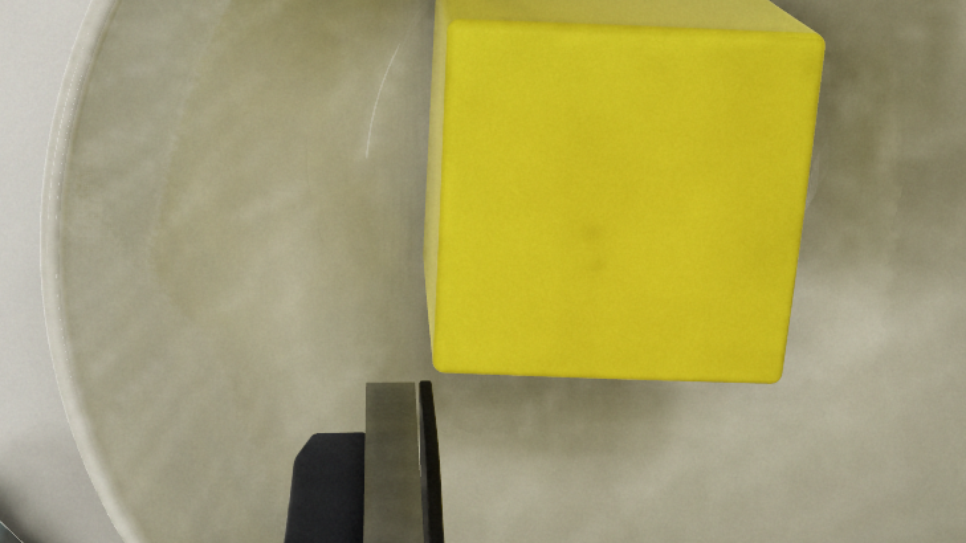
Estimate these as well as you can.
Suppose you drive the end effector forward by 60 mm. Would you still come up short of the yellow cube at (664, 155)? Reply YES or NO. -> NO
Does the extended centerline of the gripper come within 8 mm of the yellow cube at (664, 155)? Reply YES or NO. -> NO
